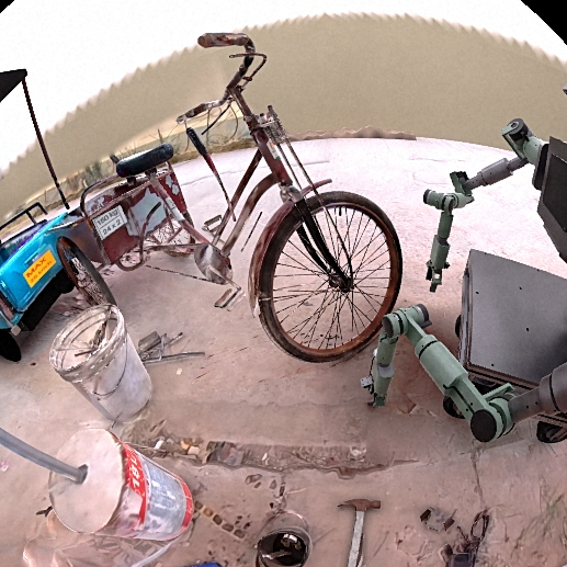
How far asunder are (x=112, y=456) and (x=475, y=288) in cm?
104.3

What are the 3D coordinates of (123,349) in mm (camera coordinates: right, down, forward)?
(-558, 221, 825)

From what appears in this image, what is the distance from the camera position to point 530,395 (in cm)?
29.2

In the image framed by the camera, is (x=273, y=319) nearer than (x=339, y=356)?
Yes

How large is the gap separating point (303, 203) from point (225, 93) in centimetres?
39.0

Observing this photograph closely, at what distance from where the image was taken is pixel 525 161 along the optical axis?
2.147 feet

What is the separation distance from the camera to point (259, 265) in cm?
73.6

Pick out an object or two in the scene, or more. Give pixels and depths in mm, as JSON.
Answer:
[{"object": "black box", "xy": [449, 552], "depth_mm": 375}]

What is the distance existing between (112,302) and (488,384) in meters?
1.56

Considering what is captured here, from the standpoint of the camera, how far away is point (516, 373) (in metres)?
0.44

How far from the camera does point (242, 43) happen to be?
15.56 inches

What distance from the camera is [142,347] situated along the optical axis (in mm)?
1159

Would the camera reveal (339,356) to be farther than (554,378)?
Yes

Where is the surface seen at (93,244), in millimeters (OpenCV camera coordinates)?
(-854, -200, 1036)

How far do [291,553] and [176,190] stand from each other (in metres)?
1.59

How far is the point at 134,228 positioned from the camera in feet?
3.79

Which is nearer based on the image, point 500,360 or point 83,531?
point 83,531

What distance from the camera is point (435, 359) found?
458 millimetres
